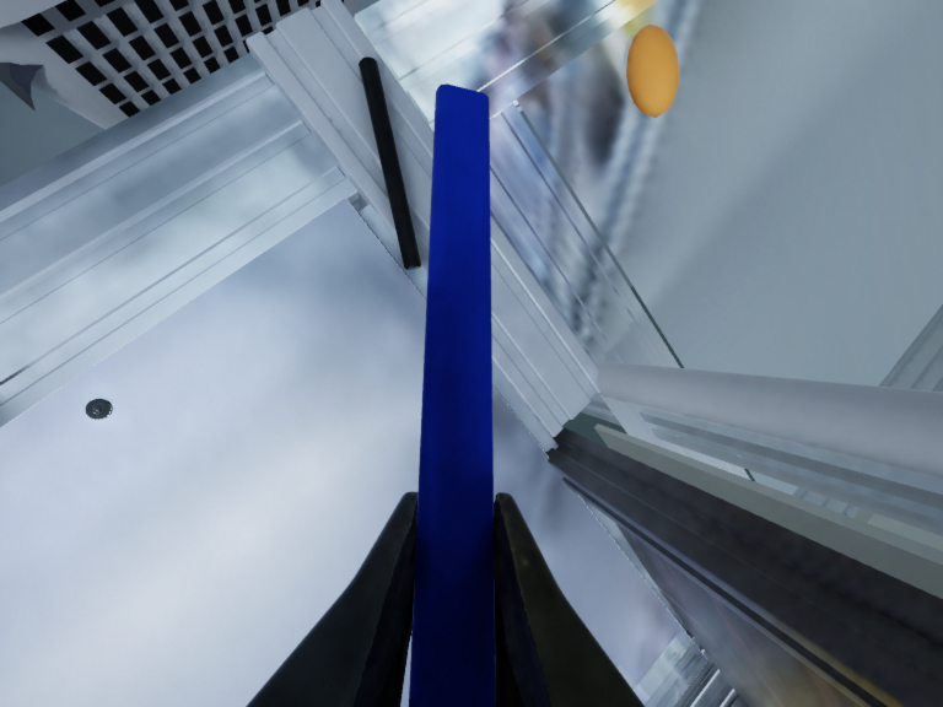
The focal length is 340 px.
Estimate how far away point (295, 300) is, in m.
0.20
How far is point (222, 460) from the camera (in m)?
0.19
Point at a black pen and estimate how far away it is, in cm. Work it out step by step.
Location: (403, 233)
Edges: (366, 56), (414, 269)
Size in the image = sqrt((414 - 366)^2 + (269 - 56)^2) = 218 px
Real size: about 12.0 cm
Depth = focal length * real size / size in the image = 340 * 12.0 / 218 = 18.7 cm
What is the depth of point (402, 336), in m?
0.21
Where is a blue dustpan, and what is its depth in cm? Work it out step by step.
Location: (450, 468)
Edges: (422, 395), (492, 395)
Size in the image = 492 - 422 = 70 px
Real size: about 1.7 cm
Depth = focal length * real size / size in the image = 340 * 1.7 / 70 = 8.3 cm
